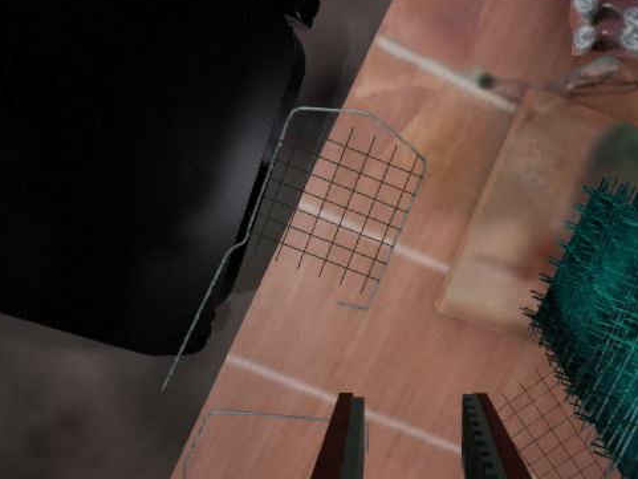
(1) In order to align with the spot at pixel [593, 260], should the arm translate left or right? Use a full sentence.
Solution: The spot at pixel [593, 260] is positioned to the gripper's right.
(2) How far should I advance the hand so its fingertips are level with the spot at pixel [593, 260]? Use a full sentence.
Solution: The gripper's remaining advance to be level with the spot at pixel [593, 260] is 14.7 centimeters.
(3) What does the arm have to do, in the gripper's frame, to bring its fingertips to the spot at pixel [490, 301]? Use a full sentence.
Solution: The fingertips will meet the spot at pixel [490, 301] after a gripper-frame move of 5.7 centimeters right, 2.1 centimeters down and 18.5 centimeters forward.
